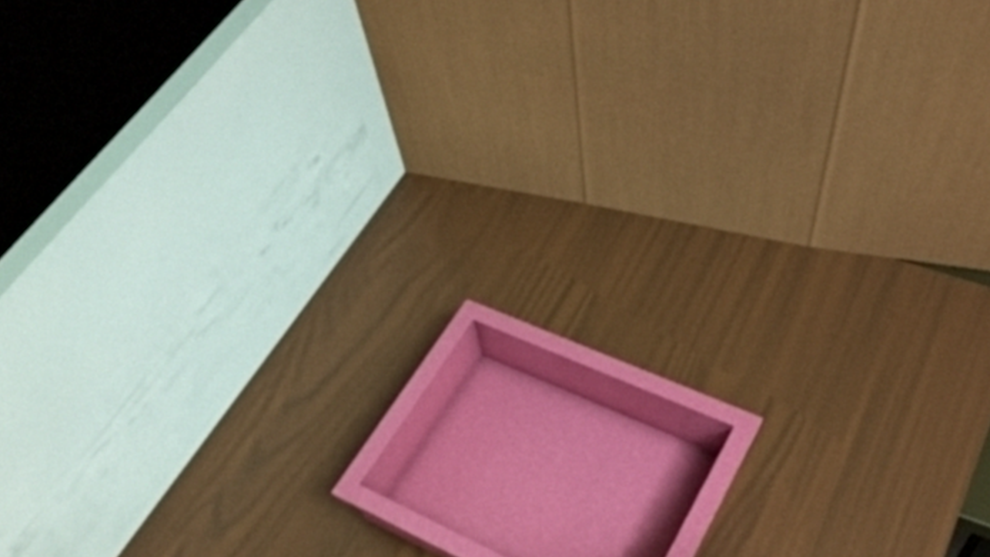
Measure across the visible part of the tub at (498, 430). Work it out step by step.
Actual size ≈ 36.4 cm
Edge pixels: (405, 387), (701, 539)
Size in pixels = sqrt((701 - 405)^2 + (539 - 387)^2) = 333 px
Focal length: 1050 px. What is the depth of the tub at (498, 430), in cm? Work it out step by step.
Depth = focal length * actual size / size in pixels = 1050 * 36.4 / 333 = 114.8 cm
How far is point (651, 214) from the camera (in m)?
1.367
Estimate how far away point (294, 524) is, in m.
1.192
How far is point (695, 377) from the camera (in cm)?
123.0
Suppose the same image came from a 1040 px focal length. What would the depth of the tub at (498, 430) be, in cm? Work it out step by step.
Depth = focal length * actual size / size in pixels = 1040 * 36.4 / 333 = 113.7 cm
